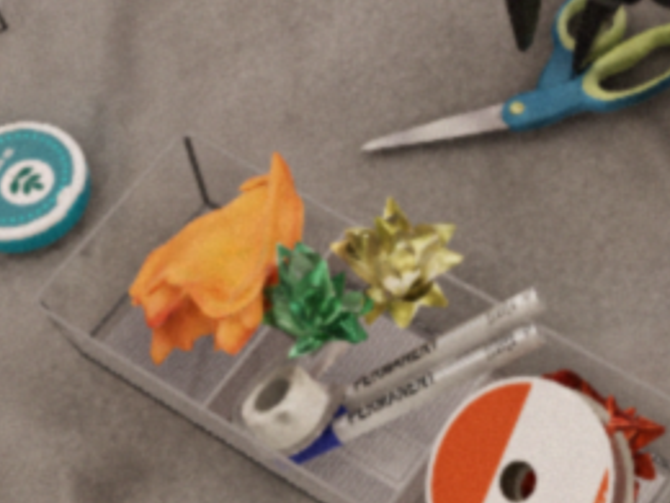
Prompt: Measure the straight-line distance from the orange cloth @ 225,256 to the green bow @ 318,315. Report lengths in mm.
Response: 67 millimeters

Prompt: Checking: how far is the marker @ 374,385 from my camera right now? Report lengths in mm.
Response: 941 millimeters

Prompt: So how far away from us is the green bow @ 318,315 in this picture? Report lengths in mm.
Response: 913 millimeters

Prompt: In this picture, how far from the camera is the surface at 166,254? Report lengths in mm.
Response: 997 millimeters

Prompt: Which has the lower depth value, the surface at 503,27 or the orange cloth @ 225,256?
Response: the orange cloth @ 225,256

